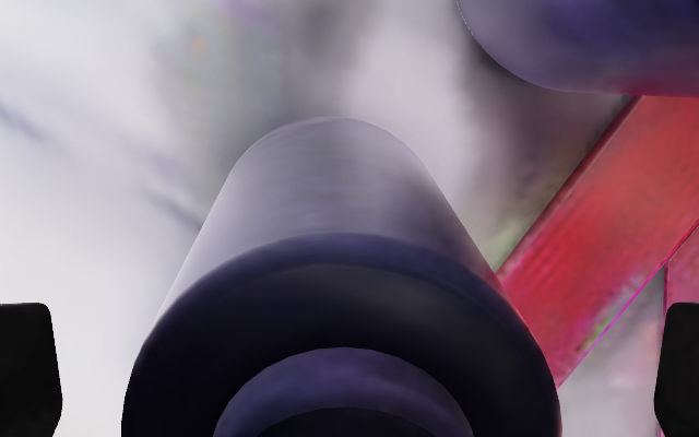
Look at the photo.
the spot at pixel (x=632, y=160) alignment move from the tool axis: 0.062m right; 0.010m up
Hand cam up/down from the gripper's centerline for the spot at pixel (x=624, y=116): up
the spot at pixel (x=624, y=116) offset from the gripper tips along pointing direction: 0.072m
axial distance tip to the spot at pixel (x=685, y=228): 0.071m
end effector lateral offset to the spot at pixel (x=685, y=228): 0.076m right
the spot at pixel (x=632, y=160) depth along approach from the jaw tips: 0.071m
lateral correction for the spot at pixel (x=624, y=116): 0.059m right
